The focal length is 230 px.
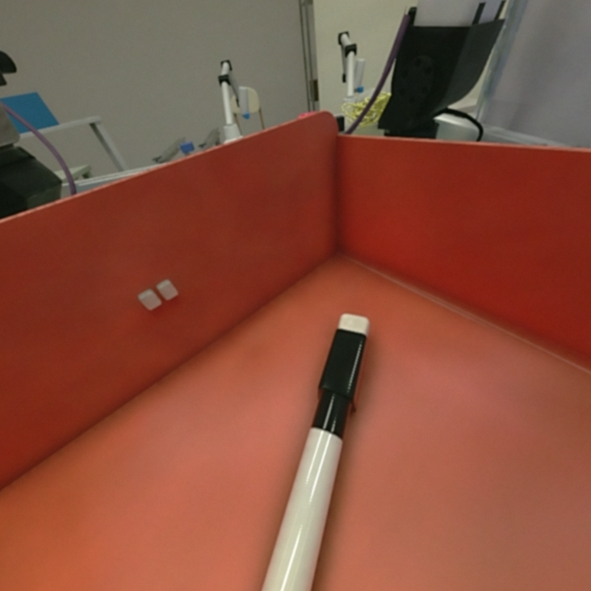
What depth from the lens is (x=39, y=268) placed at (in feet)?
0.183

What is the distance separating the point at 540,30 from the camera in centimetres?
38.5

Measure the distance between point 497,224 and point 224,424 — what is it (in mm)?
109

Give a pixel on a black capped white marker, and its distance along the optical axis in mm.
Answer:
[314,468], 57 mm

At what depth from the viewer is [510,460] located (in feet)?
0.199

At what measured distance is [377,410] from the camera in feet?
0.243

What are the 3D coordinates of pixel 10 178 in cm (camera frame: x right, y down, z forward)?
(-12.3, -5.1, 10.0)

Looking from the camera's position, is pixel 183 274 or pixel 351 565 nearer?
pixel 351 565

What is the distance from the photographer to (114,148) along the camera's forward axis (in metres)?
1.302

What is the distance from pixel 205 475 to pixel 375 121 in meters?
0.853

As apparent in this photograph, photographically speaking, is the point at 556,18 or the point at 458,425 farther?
the point at 556,18

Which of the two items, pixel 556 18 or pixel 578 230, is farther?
pixel 556 18

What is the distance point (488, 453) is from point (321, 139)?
117mm

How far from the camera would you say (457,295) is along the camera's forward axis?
94 millimetres

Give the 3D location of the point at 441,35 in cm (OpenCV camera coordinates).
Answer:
(12.6, -22.4, 19.9)

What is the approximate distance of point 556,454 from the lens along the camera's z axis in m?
0.060

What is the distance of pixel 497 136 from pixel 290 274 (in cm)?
59.6

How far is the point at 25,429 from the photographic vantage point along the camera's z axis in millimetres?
71
